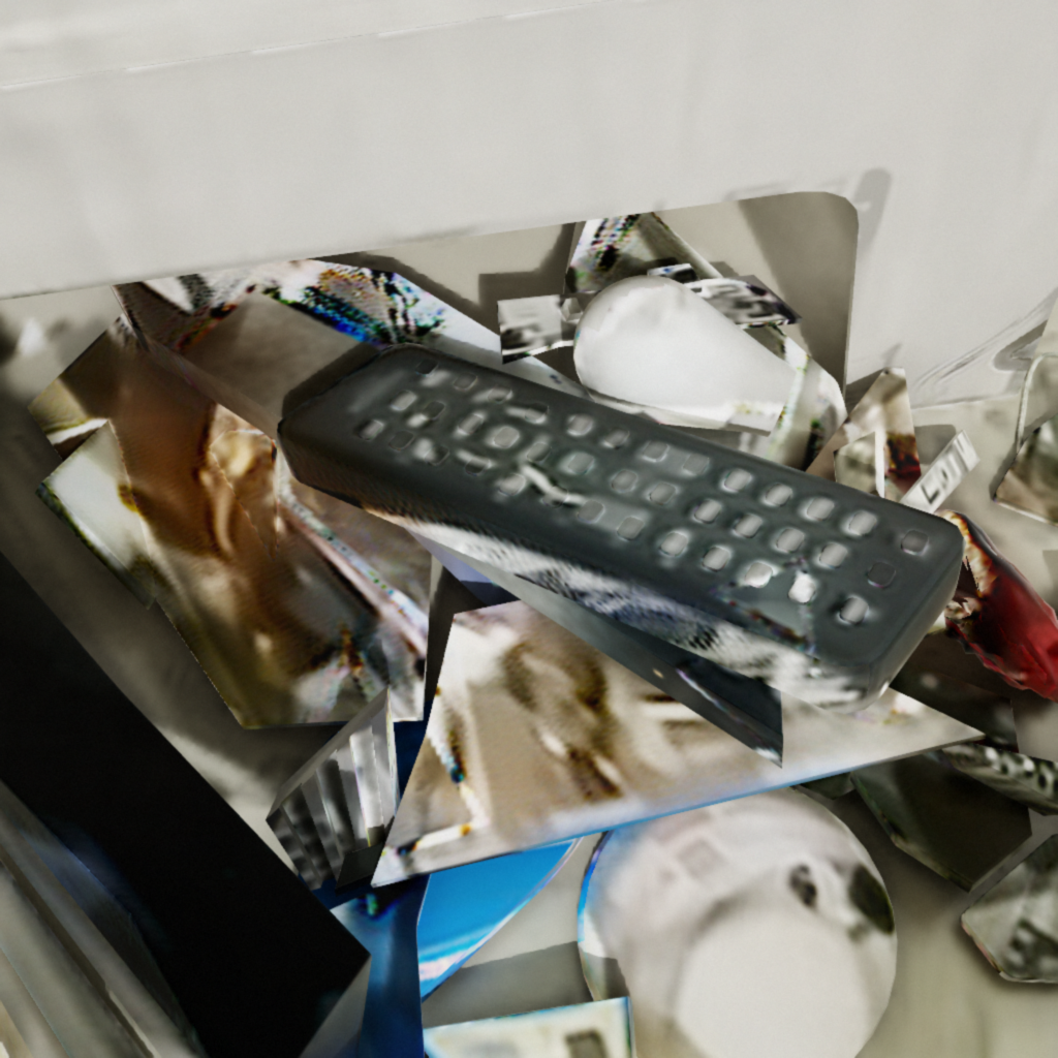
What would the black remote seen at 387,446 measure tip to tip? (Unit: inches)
6.7 inches
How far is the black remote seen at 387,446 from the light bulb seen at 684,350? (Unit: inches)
3.2 inches
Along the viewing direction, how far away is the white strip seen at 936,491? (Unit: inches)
12.5 inches
